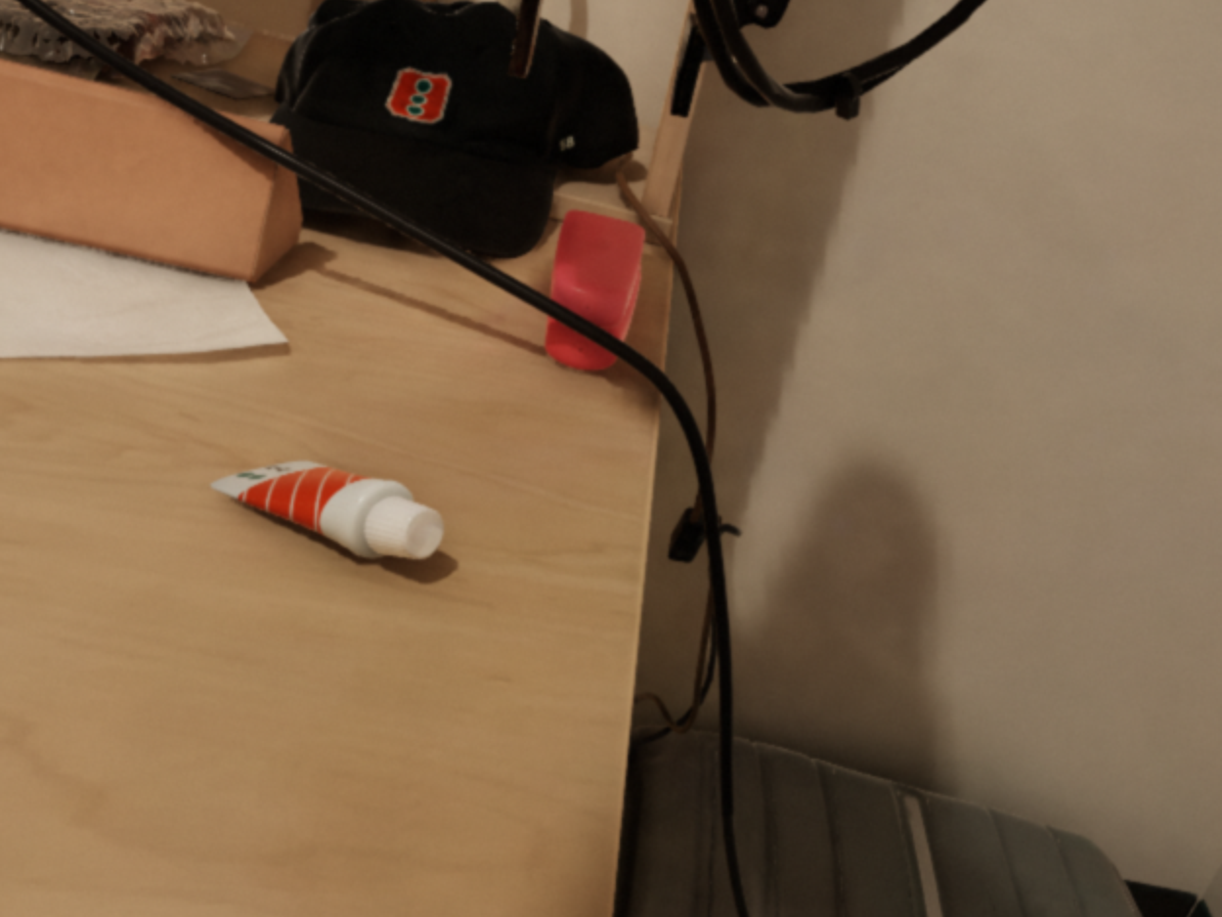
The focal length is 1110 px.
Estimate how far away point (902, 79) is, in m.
0.88
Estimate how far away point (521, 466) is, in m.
0.40
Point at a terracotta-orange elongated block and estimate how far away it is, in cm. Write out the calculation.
Pixel: (143, 184)
Opposite edges: (66, 242), (101, 84)
Apparent size = sqrt((101 - 66)**2 + (242 - 84)**2) = 162 px
Physical size ~ 6.8 cm
Depth = focal length * physical size / apparent size = 1110 * 6.8 / 162 = 46.6 cm
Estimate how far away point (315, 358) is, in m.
0.44
